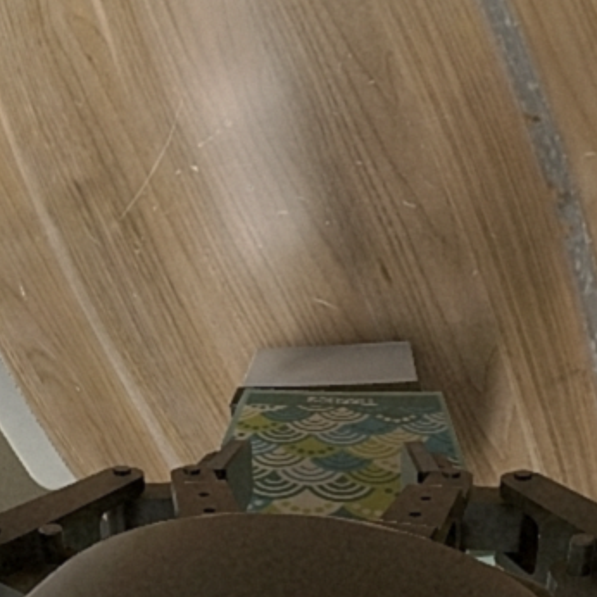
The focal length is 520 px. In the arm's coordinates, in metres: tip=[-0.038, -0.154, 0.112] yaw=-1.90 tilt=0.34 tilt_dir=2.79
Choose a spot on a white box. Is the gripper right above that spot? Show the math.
White box: at (330, 368)
Spot straight below the gripper: (338, 292)
Gap right in the picture: about -0.004 m
Gap up in the picture: about -0.040 m
Picture right, in the arm's axes = (cos(yaw), sin(yaw)) = (cos(-1.90), sin(-1.90)) = (-0.323, -0.946)
Picture up, in the arm's axes = (-sin(yaw), cos(yaw)) = (0.946, -0.323)
Move = gap right * picture right + gap up * picture up = -0.004 * (-0.323, -0.946) + (-0.040) * (0.946, -0.323) = (-0.037, 0.017) m
Target = tip + move = (-0.038, -0.154) + (-0.037, 0.017) = (-0.075, -0.137) m
Distance to move = sqrt((-0.037)^2 + 0.017^2) = 0.041 m
Lined up (within 0.02 m)? 0.041 >= 0.02, so no
